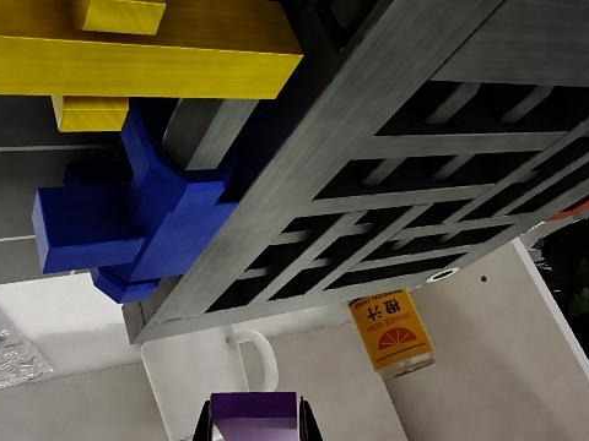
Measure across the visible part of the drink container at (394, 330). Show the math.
True size ~ 6.3 cm
Opposite edges: (363, 343), (420, 320)
Apparent size = sqrt((420 - 363)**2 + (343 - 320)**2) = 61 px
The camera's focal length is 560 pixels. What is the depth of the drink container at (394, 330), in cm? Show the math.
Depth = focal length * true size / apparent size = 560 * 6.3 / 61 = 57.8 cm
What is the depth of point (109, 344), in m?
0.473
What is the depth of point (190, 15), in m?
0.076
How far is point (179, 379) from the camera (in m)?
0.467
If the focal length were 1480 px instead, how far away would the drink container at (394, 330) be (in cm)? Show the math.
Depth = focal length * true size / apparent size = 1480 * 6.3 / 61 = 152.9 cm
